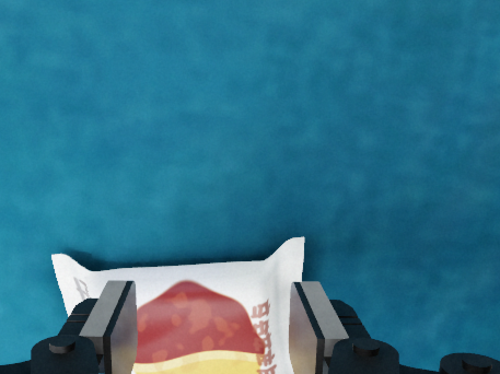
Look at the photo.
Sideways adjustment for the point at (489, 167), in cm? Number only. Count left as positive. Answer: -10.4
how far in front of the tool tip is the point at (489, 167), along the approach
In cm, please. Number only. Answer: 8.5
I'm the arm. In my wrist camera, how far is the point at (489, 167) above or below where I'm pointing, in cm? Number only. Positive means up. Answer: 2.7
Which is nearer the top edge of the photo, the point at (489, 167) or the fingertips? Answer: the point at (489, 167)
